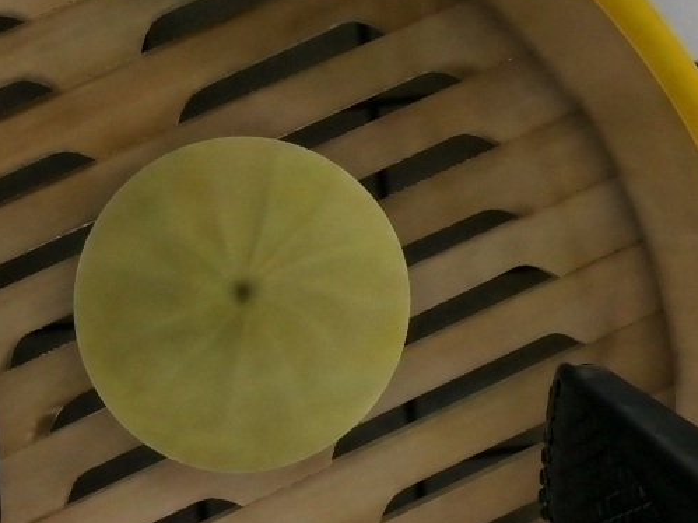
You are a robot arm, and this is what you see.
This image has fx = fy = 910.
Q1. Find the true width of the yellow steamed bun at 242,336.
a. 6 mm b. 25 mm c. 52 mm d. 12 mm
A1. c. 52 mm

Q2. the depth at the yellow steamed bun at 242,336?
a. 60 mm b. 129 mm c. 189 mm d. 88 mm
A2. b. 129 mm

